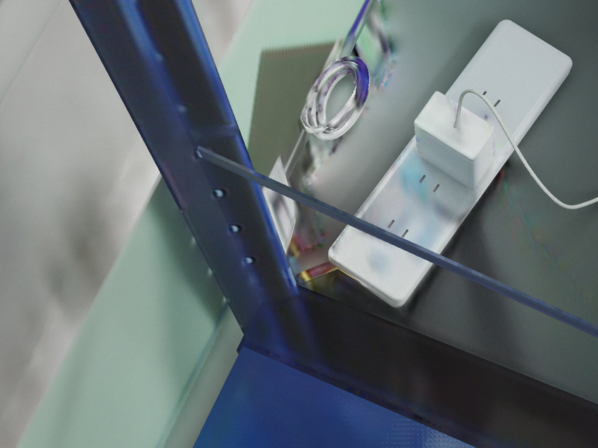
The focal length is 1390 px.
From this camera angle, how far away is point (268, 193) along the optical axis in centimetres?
106.3

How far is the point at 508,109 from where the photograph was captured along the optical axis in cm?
106.8

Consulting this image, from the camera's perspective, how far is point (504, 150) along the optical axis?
3.466ft

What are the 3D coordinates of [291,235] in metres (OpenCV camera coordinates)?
(-0.006, 0.009, 1.076)

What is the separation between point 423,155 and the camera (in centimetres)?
105.6

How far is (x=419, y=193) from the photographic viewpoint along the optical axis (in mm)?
1051

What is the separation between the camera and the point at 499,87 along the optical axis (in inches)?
42.37

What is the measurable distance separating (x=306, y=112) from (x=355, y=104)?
4.2 centimetres

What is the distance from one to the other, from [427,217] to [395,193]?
3.1cm

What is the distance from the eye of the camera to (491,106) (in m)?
0.958

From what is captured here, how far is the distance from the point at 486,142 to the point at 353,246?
127 mm

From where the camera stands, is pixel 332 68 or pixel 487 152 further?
pixel 332 68

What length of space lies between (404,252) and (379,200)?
47 mm

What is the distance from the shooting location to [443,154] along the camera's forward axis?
102.7cm

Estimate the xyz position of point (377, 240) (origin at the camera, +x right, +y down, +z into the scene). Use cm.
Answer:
(5.9, 1.3, 104.1)
